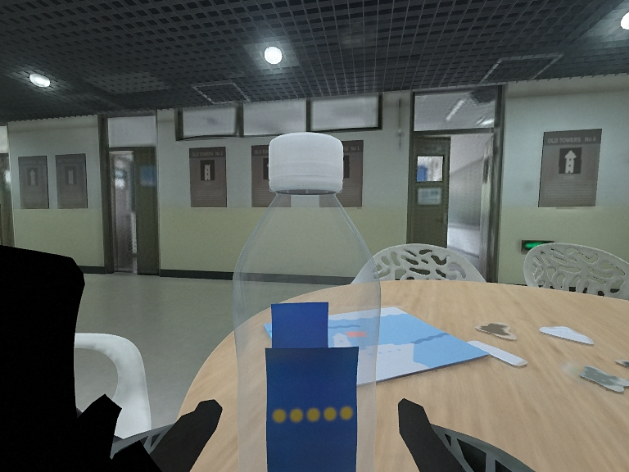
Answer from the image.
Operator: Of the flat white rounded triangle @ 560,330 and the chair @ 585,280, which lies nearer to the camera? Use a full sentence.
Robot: In the comparison between the flat white rounded triangle @ 560,330 and the chair @ 585,280, the closer to the camera is the flat white rounded triangle.
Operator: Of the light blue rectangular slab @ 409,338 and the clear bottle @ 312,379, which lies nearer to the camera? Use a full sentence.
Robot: In the comparison between the light blue rectangular slab @ 409,338 and the clear bottle @ 312,379, the closer to the camera is the clear bottle.
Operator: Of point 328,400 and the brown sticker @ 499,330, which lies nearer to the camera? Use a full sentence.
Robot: In the comparison between point 328,400 and the brown sticker @ 499,330, the closer to the camera is point 328,400.
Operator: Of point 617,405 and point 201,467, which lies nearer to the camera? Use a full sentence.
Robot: In the comparison between point 617,405 and point 201,467, the closer to the camera is point 201,467.
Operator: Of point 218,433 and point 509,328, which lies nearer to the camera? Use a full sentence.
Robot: In the comparison between point 218,433 and point 509,328, the closer to the camera is point 218,433.
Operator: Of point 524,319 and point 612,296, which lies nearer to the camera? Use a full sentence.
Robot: In the comparison between point 524,319 and point 612,296, the closer to the camera is point 524,319.
